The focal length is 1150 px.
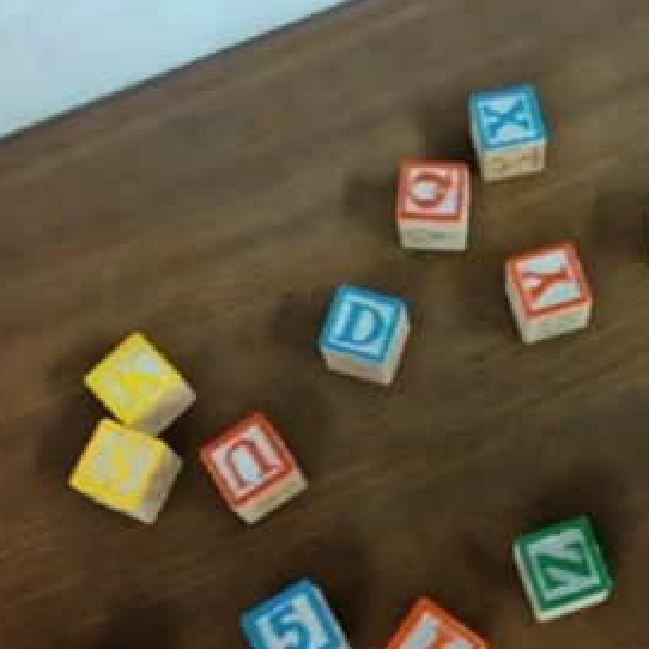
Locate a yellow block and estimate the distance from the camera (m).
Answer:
(106, 463), 0.491 m

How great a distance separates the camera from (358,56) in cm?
57.8

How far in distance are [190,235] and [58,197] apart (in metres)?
0.07

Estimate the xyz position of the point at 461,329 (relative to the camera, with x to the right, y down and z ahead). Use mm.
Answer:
(62, 2, 520)

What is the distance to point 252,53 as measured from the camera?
1.927 feet

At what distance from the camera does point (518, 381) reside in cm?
50.8

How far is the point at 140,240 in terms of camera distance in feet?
1.83

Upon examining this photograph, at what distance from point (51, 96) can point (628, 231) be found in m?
0.29

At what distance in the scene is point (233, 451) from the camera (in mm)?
484

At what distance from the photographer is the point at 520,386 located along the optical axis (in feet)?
1.66

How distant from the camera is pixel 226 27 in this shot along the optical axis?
1.893 ft

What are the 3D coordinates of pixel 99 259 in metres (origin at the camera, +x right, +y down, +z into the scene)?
(-0.107, -0.031, 0.558)

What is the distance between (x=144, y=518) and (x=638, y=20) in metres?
0.34

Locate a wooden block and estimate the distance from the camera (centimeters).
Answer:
(307,640), 45.4 centimeters

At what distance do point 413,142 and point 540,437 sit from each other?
0.16m

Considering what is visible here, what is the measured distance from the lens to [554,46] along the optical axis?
0.56 meters

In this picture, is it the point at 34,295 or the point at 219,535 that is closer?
the point at 219,535
